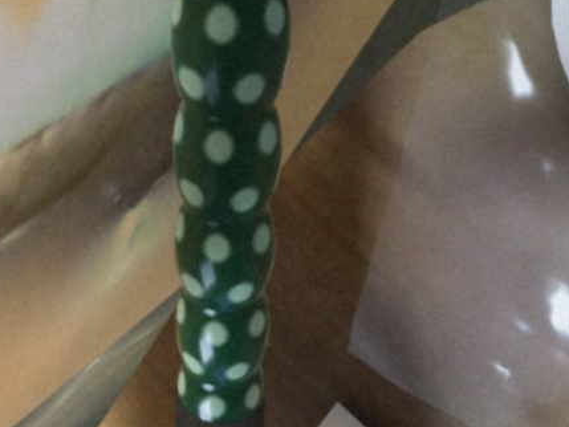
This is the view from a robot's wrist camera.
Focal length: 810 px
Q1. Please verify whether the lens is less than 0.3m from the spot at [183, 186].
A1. Yes

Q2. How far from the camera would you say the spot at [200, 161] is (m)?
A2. 0.131m

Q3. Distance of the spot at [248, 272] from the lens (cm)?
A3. 14.6cm

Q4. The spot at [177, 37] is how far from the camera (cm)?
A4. 12.2cm

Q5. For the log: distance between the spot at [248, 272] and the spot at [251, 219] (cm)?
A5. 1.0cm

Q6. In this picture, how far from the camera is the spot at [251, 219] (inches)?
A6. 5.6in

